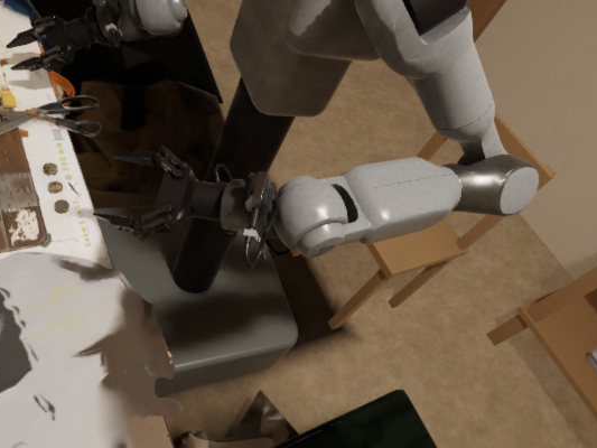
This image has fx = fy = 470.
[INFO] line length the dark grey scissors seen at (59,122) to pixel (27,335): 45.2 cm.
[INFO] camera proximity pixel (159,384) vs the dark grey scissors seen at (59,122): The dark grey scissors seen at (59,122).
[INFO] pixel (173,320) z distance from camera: 131.6 cm.
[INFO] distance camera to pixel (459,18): 56.1 cm.
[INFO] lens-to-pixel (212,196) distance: 59.8 cm.
